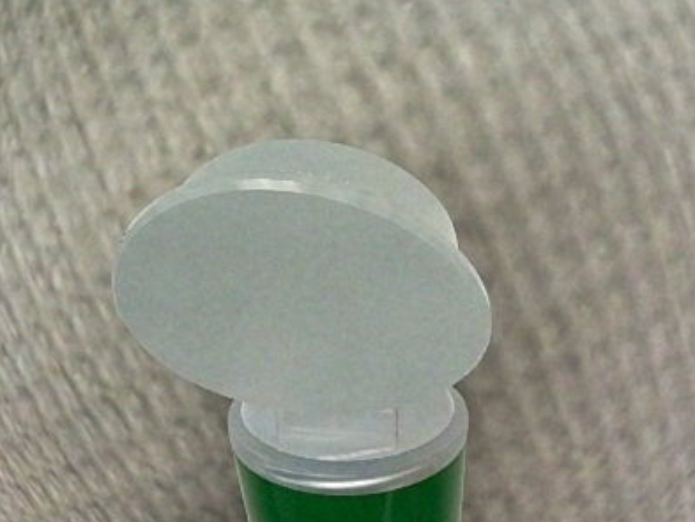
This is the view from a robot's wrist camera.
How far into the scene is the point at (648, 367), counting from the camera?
About 91 mm from the camera.

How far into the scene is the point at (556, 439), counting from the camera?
About 95 mm from the camera.

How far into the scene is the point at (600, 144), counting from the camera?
About 86 mm from the camera.

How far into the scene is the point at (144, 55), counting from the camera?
About 91 mm from the camera.

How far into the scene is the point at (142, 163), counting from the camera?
About 94 mm from the camera.

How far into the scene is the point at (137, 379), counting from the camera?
About 101 mm from the camera.

